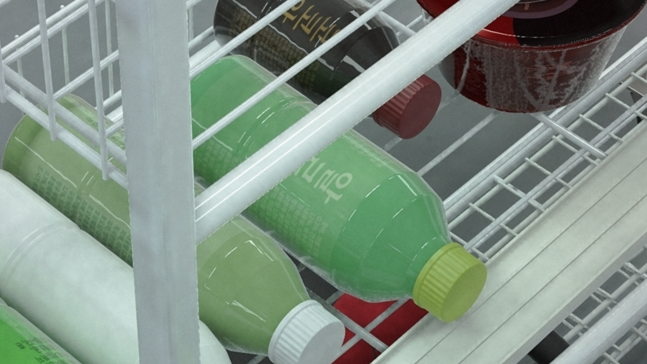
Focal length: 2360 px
### Determine whether point 509,132 or point 133,146 is closer to the camera.
point 133,146

### Work out how far point 382,81 is from the camera's viewpoint.
~30.3 inches

### Is the wire rack located at 161,128 in front of the white grooved strip located at 590,291, as seen from the camera? Return a boolean.
true

### Camera-to-point 108,5 range?
~42.4 inches

### How far back from the lens is point 104,21?
~68.0 inches

